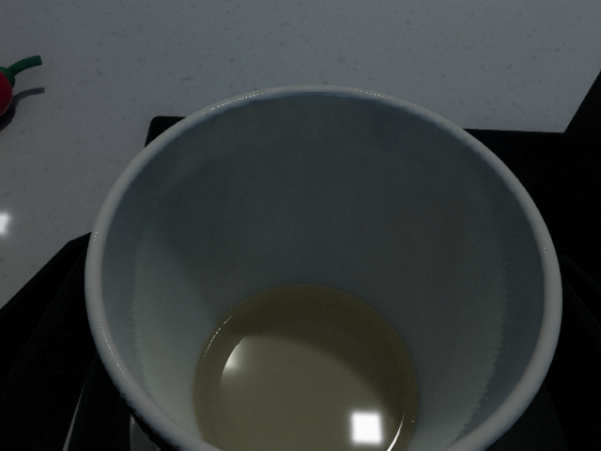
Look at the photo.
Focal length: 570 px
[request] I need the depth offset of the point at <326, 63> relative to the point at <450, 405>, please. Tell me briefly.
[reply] 17.5 cm more distance.
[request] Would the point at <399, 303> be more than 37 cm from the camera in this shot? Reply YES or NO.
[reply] NO.
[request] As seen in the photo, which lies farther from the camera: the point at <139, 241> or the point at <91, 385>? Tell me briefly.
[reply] The point at <91, 385> is farther.
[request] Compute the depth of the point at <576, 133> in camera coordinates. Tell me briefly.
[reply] About 21.7 cm from the camera.
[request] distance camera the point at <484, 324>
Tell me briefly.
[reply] About 13.5 cm.
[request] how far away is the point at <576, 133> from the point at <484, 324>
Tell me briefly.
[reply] About 11.7 cm apart.
